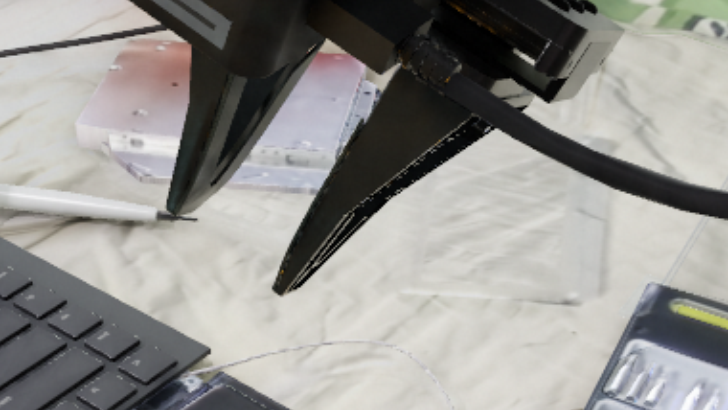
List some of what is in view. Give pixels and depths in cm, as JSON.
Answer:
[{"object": "black bit case", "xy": [686, 351], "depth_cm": 55.1}]

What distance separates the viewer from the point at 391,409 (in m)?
0.55

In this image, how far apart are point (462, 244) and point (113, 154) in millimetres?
172

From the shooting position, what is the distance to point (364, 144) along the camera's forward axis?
0.36m

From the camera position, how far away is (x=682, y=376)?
21.20 inches

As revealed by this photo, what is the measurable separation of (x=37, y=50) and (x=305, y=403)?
0.30 metres

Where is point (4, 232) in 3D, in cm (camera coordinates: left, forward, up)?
(15.7, 64.6, -1.2)

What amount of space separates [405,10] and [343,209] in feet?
0.27

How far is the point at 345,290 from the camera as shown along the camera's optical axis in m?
0.61

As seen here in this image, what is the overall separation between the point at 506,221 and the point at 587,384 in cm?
11.2

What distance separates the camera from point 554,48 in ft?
1.11

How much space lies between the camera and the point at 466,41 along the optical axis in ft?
1.19

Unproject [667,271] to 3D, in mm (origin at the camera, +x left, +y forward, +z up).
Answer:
(-123, 625, -27)

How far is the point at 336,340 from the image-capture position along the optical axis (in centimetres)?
58.3

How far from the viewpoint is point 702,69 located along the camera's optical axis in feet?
2.53
